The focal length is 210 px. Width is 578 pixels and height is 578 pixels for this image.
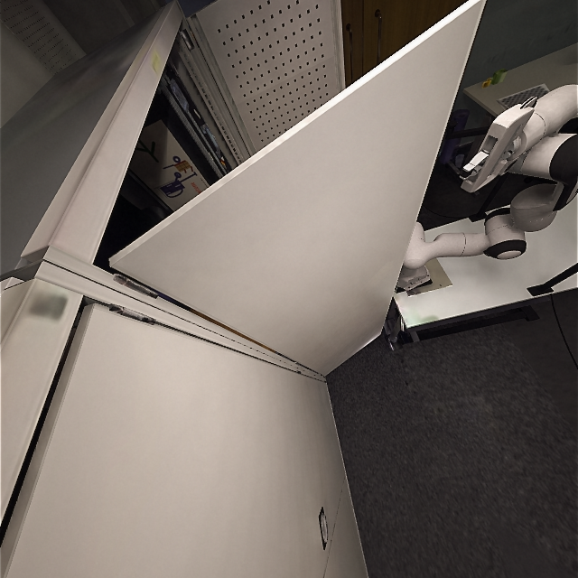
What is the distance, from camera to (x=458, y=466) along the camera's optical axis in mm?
1454

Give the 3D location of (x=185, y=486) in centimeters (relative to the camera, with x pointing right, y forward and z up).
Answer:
(-14.6, 30.0, -27.8)

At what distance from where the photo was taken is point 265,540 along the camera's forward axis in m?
0.44

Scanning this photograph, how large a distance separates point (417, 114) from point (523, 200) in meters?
0.65

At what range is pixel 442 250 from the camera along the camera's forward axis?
0.96 m

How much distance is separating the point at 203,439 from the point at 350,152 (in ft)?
1.75

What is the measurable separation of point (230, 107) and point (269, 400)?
1420 millimetres

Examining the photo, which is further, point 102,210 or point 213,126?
point 213,126

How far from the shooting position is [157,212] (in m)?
1.24

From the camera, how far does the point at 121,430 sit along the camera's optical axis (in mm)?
242

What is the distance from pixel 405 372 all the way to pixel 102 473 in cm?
200.7

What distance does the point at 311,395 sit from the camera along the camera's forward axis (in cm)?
120.1

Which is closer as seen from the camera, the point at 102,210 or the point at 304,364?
the point at 102,210

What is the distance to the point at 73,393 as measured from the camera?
211 mm

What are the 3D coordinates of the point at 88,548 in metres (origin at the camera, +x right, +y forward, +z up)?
(-0.180, 0.191, -0.233)

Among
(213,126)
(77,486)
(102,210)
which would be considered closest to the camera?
(77,486)

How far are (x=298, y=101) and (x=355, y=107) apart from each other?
116.4 cm

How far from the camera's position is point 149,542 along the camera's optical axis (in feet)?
0.78

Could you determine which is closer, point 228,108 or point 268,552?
point 268,552

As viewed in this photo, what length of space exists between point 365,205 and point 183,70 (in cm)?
122.1

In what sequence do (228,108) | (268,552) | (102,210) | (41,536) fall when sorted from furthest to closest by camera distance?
1. (228,108)
2. (268,552)
3. (102,210)
4. (41,536)

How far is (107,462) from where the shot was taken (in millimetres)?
221

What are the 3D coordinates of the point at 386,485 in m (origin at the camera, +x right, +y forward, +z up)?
(0.692, 1.518, -1.401)
